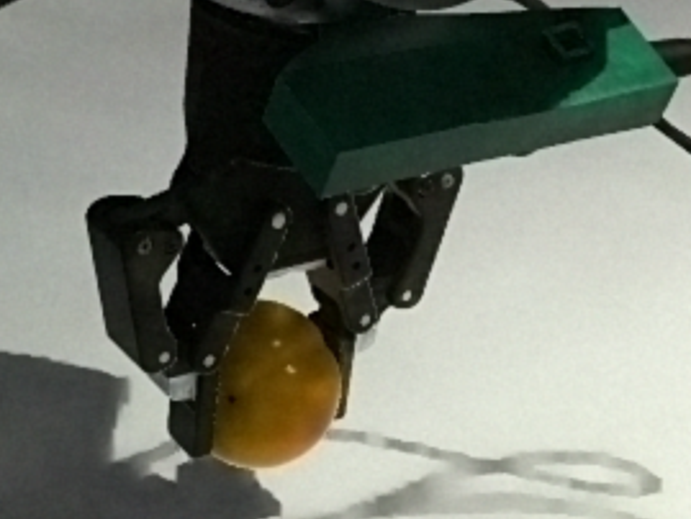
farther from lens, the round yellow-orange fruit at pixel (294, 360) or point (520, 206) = point (520, 206)
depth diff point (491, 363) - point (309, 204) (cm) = 23.3
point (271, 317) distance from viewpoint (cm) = 74.2
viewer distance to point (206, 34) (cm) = 66.6
